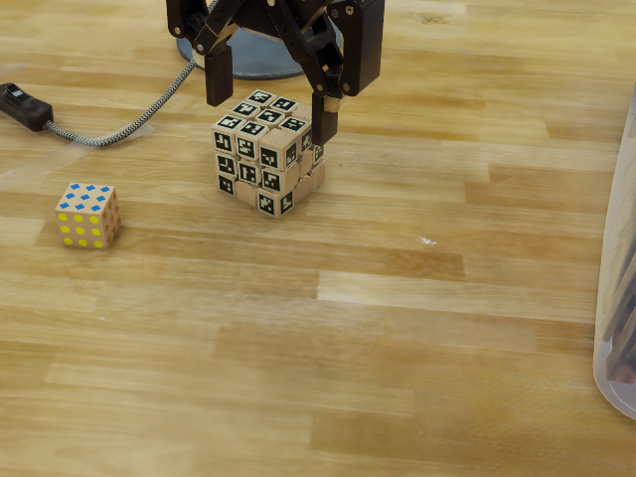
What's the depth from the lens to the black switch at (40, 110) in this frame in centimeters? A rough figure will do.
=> ~63 centimeters
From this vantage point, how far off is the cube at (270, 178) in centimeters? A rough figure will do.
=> ~55 centimeters
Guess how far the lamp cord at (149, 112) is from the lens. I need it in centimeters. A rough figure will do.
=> ~63 centimeters
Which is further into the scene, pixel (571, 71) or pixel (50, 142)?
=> Pixel (571, 71)
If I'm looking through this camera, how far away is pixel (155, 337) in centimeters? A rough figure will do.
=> ~48 centimeters
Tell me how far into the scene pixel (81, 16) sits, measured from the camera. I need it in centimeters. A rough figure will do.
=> ~79 centimeters
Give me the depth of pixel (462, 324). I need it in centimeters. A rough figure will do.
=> ~49 centimeters
